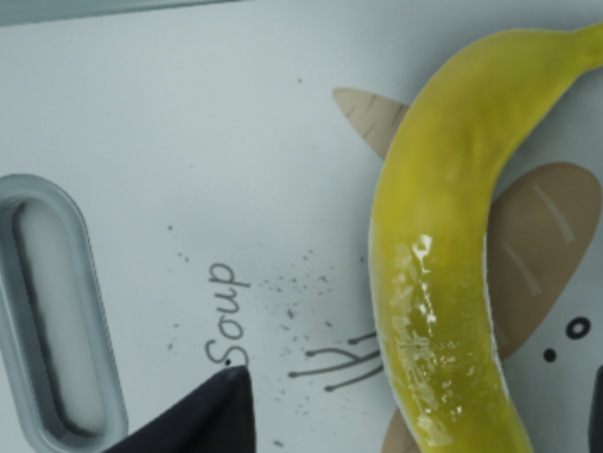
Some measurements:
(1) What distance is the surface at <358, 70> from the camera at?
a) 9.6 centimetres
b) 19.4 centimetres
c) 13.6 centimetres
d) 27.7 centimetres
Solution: b) 19.4 centimetres
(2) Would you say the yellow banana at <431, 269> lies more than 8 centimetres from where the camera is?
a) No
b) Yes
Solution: b) Yes
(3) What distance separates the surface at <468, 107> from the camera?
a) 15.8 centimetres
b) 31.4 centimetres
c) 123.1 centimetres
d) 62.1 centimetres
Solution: a) 15.8 centimetres
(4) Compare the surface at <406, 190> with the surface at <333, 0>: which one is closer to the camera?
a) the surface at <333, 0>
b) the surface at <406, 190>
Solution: b) the surface at <406, 190>
